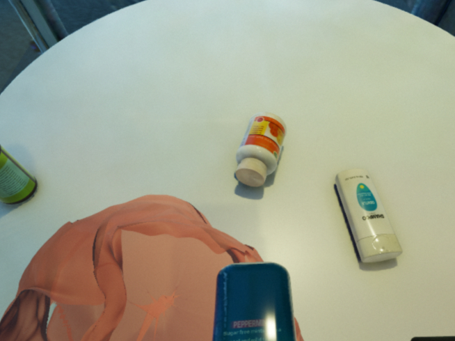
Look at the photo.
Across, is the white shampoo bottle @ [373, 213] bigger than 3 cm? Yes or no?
yes
